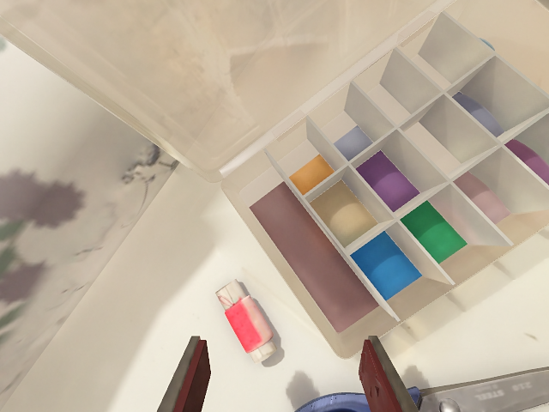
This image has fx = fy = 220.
As the crow flies, the pink thread spool located at 259,351 to the point at 391,181 is 13.4 centimetres.
The camera sees the pink thread spool located at 259,351 at a depth of 13.6 centimetres.
Looking at the point at 199,409 and the point at 352,305, the one further back is the point at 352,305.
Judging by eye, the point at 423,406 is 11.7 centimetres from the camera.
Relative to the camera, the point at 428,189 sits at a depth of 13.1 centimetres.
The image puts the point at 391,181 at a depth of 13.4 centimetres.
Measured from the camera, the point at 448,32 is 12.9 centimetres away.
The range from the camera to the point at 515,162 is 11.0 centimetres.
